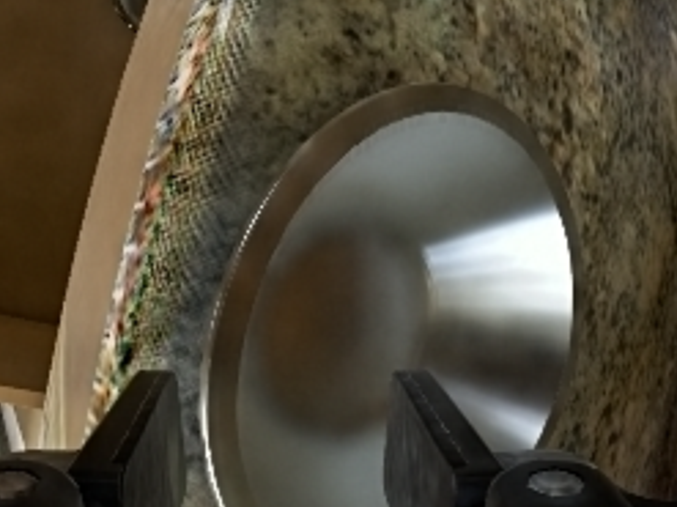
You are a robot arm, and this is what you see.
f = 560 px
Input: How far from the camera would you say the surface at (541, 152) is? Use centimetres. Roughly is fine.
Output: 16 cm.
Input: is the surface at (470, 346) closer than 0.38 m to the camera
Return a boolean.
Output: True
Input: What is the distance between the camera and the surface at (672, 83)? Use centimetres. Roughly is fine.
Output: 37 cm.
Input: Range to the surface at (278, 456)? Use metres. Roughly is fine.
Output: 0.15 m.
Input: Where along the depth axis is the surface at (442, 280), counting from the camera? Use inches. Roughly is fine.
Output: 8 in.
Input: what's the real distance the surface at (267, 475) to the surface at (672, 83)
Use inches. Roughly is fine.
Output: 16 in.
